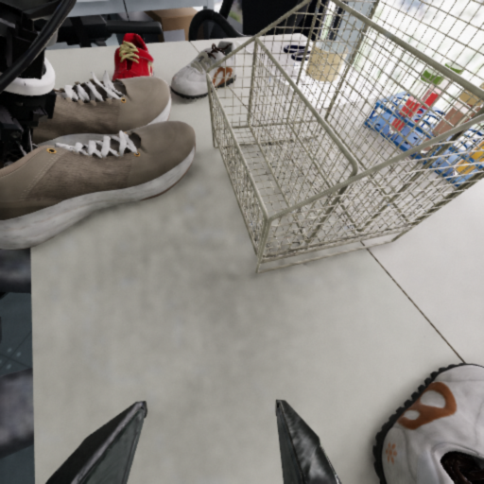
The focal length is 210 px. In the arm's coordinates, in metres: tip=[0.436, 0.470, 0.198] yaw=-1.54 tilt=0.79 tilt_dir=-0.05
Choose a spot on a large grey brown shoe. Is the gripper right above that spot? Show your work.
Large grey brown shoe: pixel (55, 173)
Going straight down, the gripper lands at: (217, 382)
Gap right in the picture: about -0.178 m
Gap up in the picture: about 0.187 m
Picture right, in the arm's axes = (cos(yaw), sin(yaw)) = (cos(-1.54), sin(-1.54)) = (0.031, -1.000)
Picture up, in the arm's axes = (-sin(yaw), cos(yaw)) = (1.000, 0.031)
Move = gap right * picture right + gap up * picture up = -0.178 * (0.031, -1.000) + 0.187 * (1.000, 0.031) = (0.181, 0.184) m
New position = tip + move = (0.436, 0.470) + (0.181, 0.184) = (0.617, 0.654) m
Length of the move = sqrt(0.181^2 + 0.184^2) = 0.258 m
Lined up (within 0.02 m)? 0.258 >= 0.02, so no
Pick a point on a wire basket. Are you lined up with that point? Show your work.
Wire basket: pixel (463, 81)
Going straight down, the gripper lands at: (217, 382)
Gap right in the picture: about 0.156 m
Gap up in the picture: about 0.175 m
Picture right, in the arm's axes = (cos(yaw), sin(yaw)) = (cos(-1.54), sin(-1.54)) = (0.031, -1.000)
Picture up, in the arm's axes = (-sin(yaw), cos(yaw)) = (1.000, 0.031)
Move = gap right * picture right + gap up * picture up = 0.156 * (0.031, -1.000) + 0.175 * (1.000, 0.031) = (0.180, -0.151) m
New position = tip + move = (0.436, 0.470) + (0.180, -0.151) = (0.616, 0.319) m
Length of the move = sqrt(0.180^2 + (-0.151)^2) = 0.235 m
Lined up (within 0.02 m)? 0.235 >= 0.02, so no
